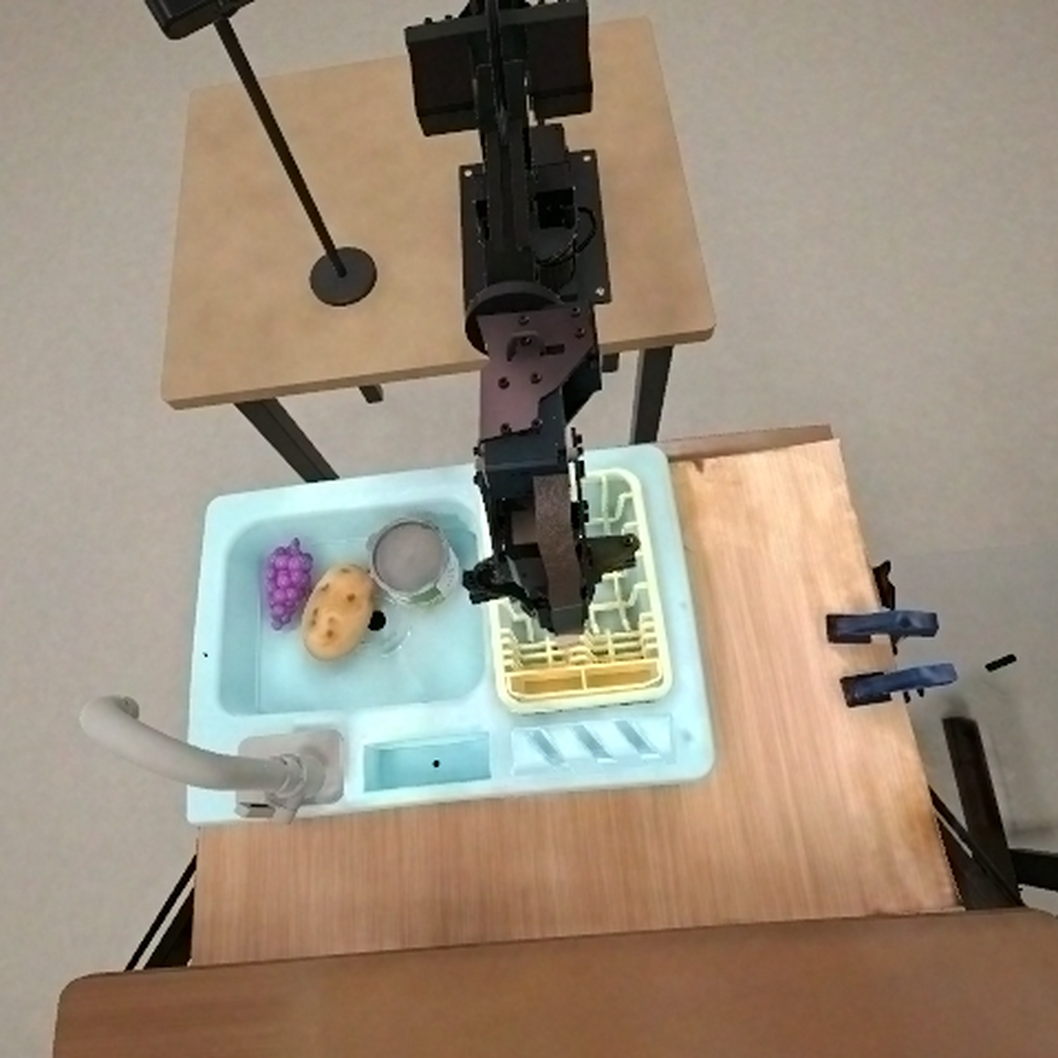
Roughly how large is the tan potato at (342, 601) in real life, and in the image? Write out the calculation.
Real size ≈ 8.3 cm
Opposite edges: (317, 660), (358, 566)
Size in the image = √((358 - 317)² + (660 - 566)²) = 103 px
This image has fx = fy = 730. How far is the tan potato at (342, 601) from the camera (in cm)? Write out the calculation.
Distance = focal length × real size / size in the image = 730 × 8.3 / 103 = 58.8 cm
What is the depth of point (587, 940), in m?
0.464
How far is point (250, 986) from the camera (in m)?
0.475
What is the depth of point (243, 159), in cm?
89.7
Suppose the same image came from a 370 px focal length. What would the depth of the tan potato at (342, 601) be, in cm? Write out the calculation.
Distance = focal length × real size / size in the image = 370 × 8.3 / 103 = 29.8 cm
